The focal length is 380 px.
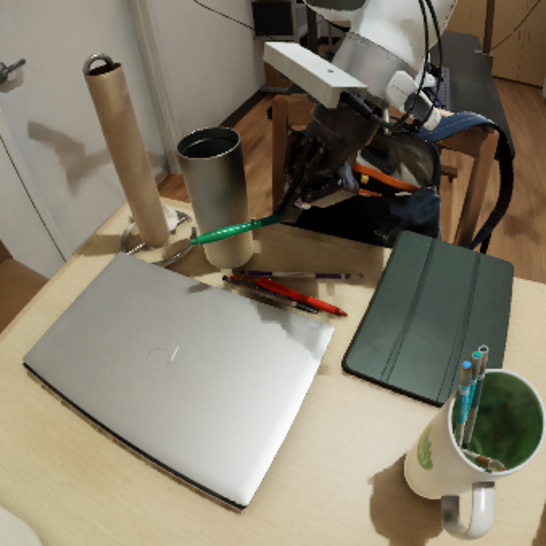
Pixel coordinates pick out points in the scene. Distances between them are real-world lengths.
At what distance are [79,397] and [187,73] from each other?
1900 millimetres

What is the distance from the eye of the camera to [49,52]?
108.7 cm

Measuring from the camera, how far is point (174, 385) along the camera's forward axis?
40.2 centimetres

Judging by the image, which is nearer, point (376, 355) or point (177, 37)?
point (376, 355)

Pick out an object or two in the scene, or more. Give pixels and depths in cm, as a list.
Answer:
- tall brown cylinder (131,165): 45.5 cm
- dark green tablet case (442,293): 46.8 cm
- laptop (163,342): 44.1 cm
- steel tumbler (215,210): 45.4 cm

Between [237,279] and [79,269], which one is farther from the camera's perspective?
[79,269]

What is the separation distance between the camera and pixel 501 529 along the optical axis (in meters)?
0.278

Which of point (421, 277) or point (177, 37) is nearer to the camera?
point (421, 277)

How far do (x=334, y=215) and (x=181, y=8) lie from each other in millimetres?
1711

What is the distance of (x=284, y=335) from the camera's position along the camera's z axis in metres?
0.440

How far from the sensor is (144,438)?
35.9 centimetres

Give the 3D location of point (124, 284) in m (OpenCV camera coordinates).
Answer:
(-0.209, 0.020, 0.505)

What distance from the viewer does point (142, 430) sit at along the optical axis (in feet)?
1.198

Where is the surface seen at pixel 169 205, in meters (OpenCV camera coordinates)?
(-0.187, -0.121, 0.653)

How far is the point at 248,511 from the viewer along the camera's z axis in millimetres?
326

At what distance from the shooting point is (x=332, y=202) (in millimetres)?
407

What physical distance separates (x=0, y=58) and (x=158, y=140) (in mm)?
1054

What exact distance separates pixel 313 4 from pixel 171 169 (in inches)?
74.57
